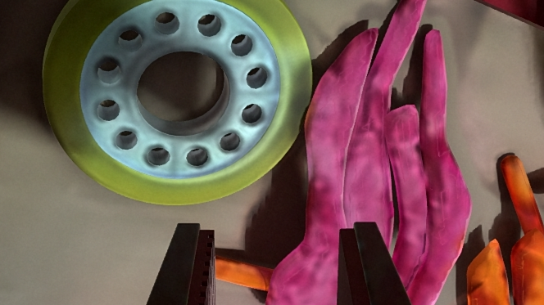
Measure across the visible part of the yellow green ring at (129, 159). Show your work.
True span ≈ 6.6 cm
Edge pixels: (44, 102), (309, 102)
Span in pixels = 309 - 44 = 265 px
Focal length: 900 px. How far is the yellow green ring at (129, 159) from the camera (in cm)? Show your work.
Depth = focal length * true span / span in pixels = 900 * 6.6 / 265 = 22.4 cm
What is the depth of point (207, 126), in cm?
23.0
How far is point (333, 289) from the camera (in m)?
0.252
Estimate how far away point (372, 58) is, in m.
0.234
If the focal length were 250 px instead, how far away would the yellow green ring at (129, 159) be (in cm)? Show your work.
Depth = focal length * true span / span in pixels = 250 * 6.6 / 265 = 6.2 cm
